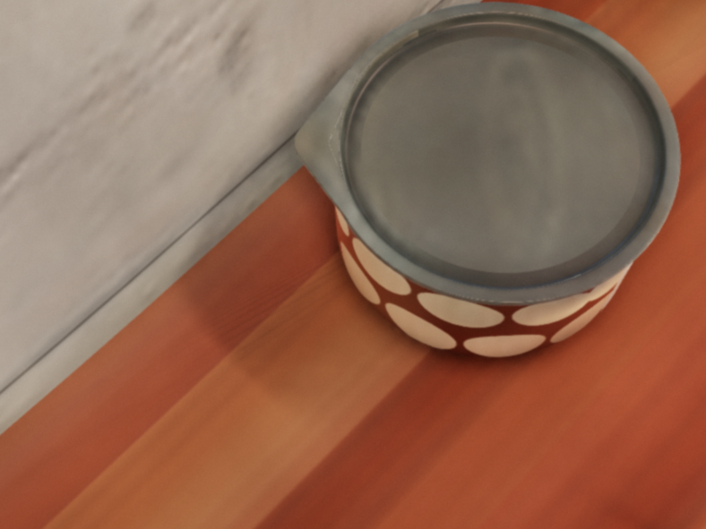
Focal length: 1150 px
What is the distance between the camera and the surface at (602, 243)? 20.3 centimeters
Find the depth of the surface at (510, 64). 22.1 centimeters
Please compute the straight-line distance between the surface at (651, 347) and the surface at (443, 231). 5.3 centimeters
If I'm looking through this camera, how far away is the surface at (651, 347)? 22.7 centimeters
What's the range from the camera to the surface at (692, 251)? 23.6 centimeters
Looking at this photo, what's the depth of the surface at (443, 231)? 20.5 centimeters
